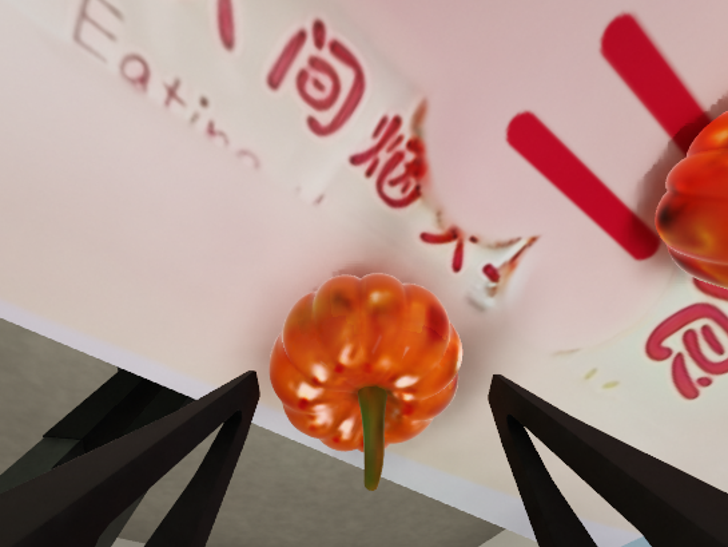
From the viewpoint of this photo, the orange pumpkin at (339,353) is 88 millimeters away.
As for pixel (556,511) and pixel (645,483), the farther away is pixel (556,511).
Pixel (413,415) lies at a distance from the orange pumpkin at (339,353) of about 41 millimeters.
Pixel (413,415) is at a depth of 99 millimeters.
The actual distance between pixel (536,464) and pixel (60,450) is close to 579 millimeters.
The 3D distance between pixel (645,483) and pixel (294,502) comes to 2014 millimeters.
